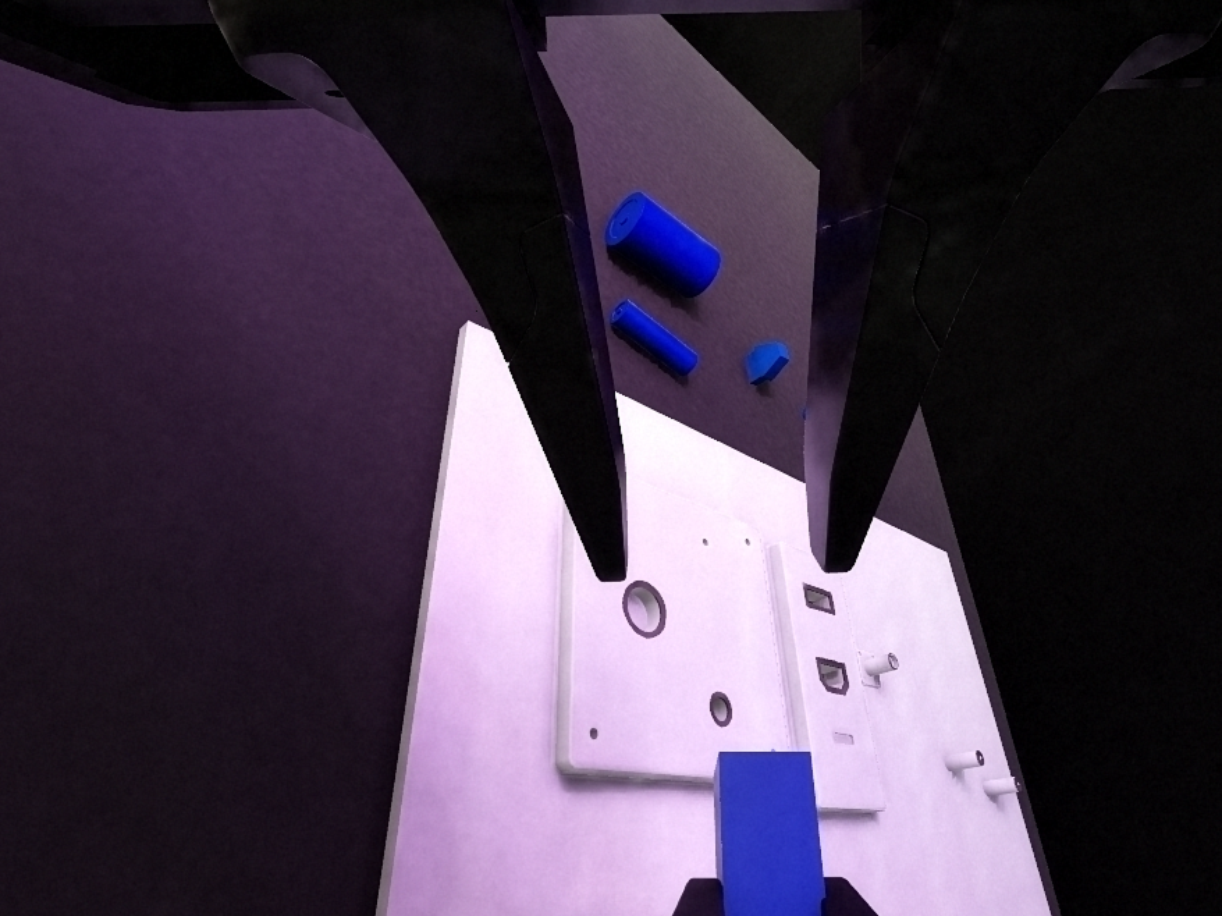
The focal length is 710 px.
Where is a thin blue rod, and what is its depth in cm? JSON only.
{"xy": [664, 350], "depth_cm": 36.4}
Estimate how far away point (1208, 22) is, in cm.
7.0
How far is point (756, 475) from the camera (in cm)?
38.0
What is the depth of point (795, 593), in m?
0.342
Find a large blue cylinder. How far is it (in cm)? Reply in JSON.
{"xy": [628, 226], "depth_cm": 37.5}
